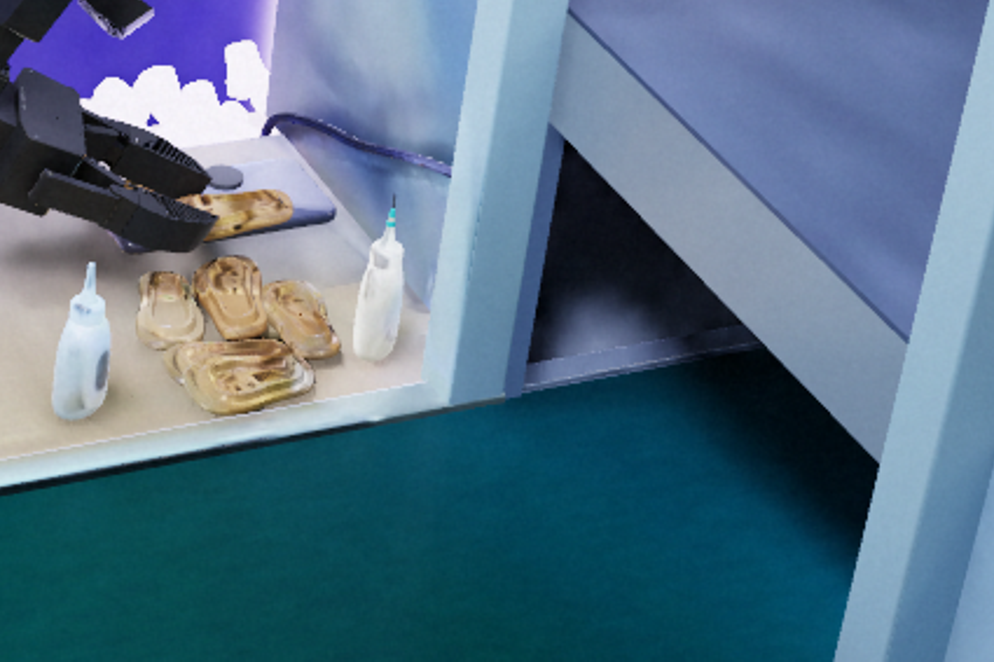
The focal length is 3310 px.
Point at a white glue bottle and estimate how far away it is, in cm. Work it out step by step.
Position in the image: (370, 342)
Endpoints: (371, 362), (395, 194)
Size in pixels = √((395 - 371)² + (362 - 194)²) = 170 px
Physical size ≈ 11.4 cm
Distance from the camera = focal length × physical size / size in pixels = 3310 × 11.4 / 170 = 222.0 cm
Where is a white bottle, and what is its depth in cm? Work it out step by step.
Position in the image: (78, 347)
Endpoints: (75, 418), (94, 264)
Size in pixels = √((94 - 75)² + (418 - 264)²) = 155 px
Physical size ≈ 10.0 cm
Distance from the camera = focal length × physical size / size in pixels = 3310 × 10.0 / 155 = 213.5 cm
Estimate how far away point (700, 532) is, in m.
2.009
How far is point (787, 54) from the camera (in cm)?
195.0
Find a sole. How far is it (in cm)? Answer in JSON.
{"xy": [265, 204], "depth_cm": 216.6}
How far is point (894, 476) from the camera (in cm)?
164.8
